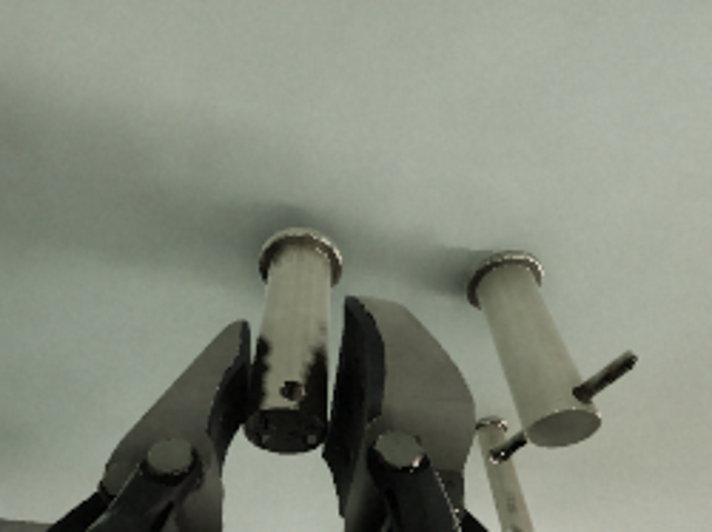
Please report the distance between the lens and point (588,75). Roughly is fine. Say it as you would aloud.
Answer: Fourteen centimetres.
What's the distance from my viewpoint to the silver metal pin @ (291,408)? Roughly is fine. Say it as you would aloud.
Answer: Nine centimetres.
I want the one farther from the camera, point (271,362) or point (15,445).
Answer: Point (15,445).
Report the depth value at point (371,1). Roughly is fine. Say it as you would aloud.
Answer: Thirteen centimetres.
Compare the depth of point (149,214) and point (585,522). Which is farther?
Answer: Point (585,522).
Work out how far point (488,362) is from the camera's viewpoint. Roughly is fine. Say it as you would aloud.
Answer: Twenty centimetres.
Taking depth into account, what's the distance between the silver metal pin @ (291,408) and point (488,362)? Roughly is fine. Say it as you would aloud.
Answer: Thirteen centimetres.
